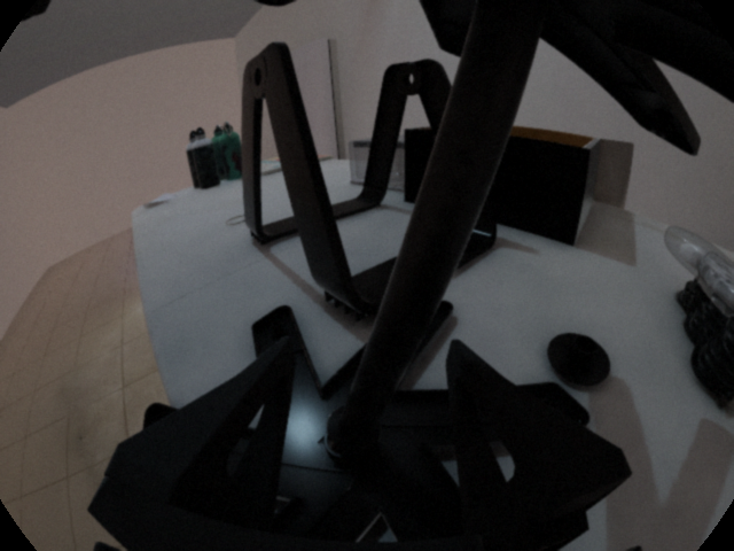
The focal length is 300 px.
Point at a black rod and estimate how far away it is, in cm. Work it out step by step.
Location: (426, 247)
Edge pixels: (411, 215), (470, 236)
Size in pixels = √((470 − 411)² + (236 − 215)²) = 63 px
Actual size ≈ 1.5 cm
Depth = focal length × actual size / size in pixels = 300 × 1.5 / 63 = 7.1 cm
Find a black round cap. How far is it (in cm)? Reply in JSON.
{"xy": [576, 357], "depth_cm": 15.5}
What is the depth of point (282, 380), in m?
0.100
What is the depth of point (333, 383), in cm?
16.9
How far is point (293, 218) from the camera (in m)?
0.426
